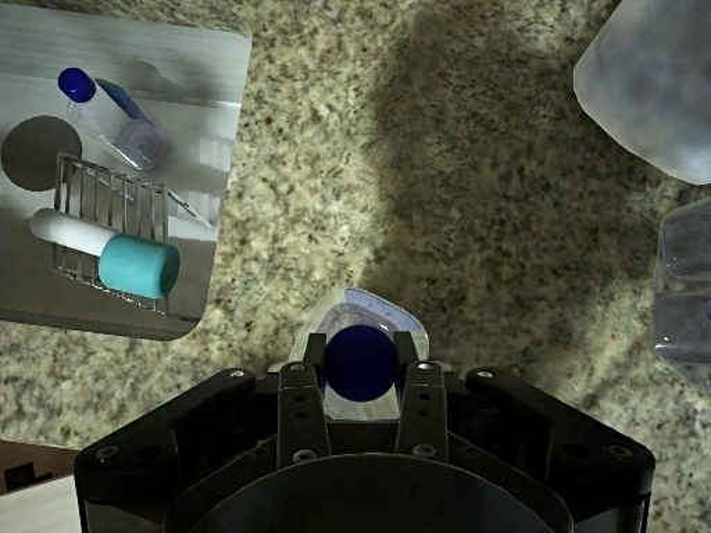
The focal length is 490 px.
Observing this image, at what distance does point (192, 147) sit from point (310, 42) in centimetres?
28.2

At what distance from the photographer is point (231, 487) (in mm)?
104

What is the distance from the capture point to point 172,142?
68.0 cm

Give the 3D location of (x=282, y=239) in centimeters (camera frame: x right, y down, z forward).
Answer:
(-6.6, -2.5, 44.2)

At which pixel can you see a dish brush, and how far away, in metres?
[150, 274], 0.418 metres

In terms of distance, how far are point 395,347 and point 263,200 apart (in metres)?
0.290

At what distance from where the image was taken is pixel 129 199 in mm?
638

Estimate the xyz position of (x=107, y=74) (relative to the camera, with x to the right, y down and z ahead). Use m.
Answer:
(-0.336, -0.261, 0.660)

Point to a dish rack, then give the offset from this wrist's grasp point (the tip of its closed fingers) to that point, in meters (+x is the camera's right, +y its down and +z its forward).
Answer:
[161,189], offset (-0.194, -0.114, 0.274)

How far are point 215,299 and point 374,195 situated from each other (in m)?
0.171

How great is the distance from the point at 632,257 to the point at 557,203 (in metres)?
0.083

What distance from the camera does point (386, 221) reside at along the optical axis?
44.6cm

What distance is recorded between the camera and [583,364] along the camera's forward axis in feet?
1.410

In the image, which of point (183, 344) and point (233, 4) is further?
point (233, 4)

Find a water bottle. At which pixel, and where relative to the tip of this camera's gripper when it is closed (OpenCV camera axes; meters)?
(140, 142), offset (-0.271, -0.194, 0.402)

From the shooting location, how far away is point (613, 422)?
16.64 inches

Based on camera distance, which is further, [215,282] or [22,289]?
[22,289]

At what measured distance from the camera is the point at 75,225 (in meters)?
0.445

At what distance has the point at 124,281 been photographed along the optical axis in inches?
16.62

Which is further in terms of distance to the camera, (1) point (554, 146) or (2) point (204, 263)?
(2) point (204, 263)
